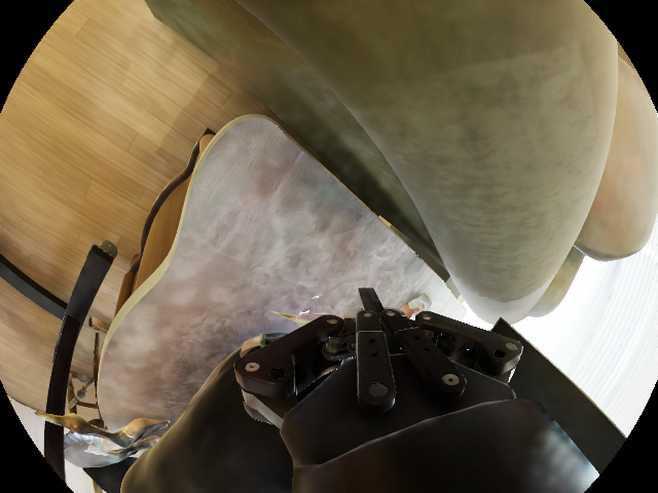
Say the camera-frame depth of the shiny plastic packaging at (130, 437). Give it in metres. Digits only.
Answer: 0.150
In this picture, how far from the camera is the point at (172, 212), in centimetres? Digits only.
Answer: 35.2
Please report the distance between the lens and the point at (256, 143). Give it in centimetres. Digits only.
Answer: 13.0
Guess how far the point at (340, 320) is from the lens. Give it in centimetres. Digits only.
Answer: 11.5
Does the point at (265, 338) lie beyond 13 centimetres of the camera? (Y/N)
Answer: Y
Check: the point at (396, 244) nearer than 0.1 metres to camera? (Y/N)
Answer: N
